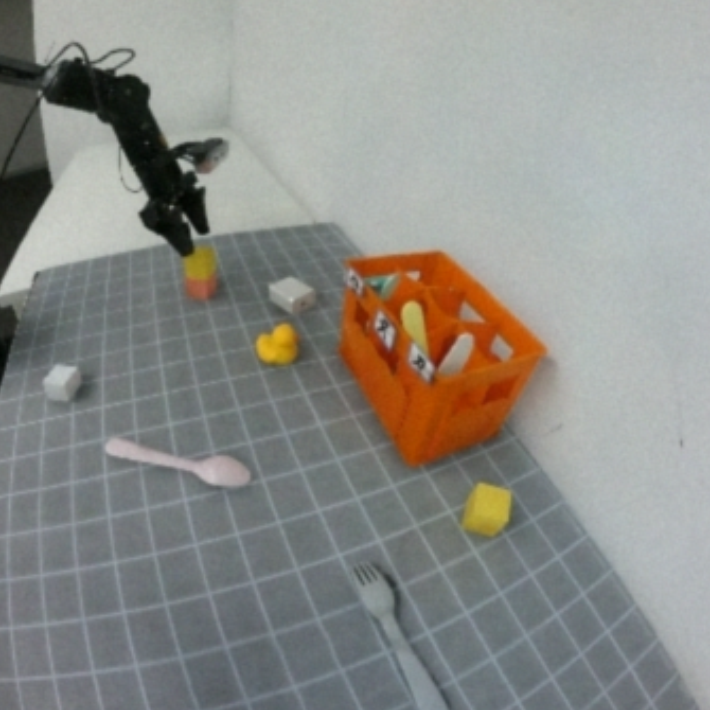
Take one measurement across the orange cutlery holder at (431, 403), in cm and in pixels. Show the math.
True size ≈ 24.1 cm
Opposite edges: (384, 254), (495, 436)
Size in pixels = √((495 − 384)² + (436 − 254)²) = 213 px
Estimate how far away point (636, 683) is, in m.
0.239
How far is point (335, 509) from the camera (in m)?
0.372
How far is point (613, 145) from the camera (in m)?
0.268
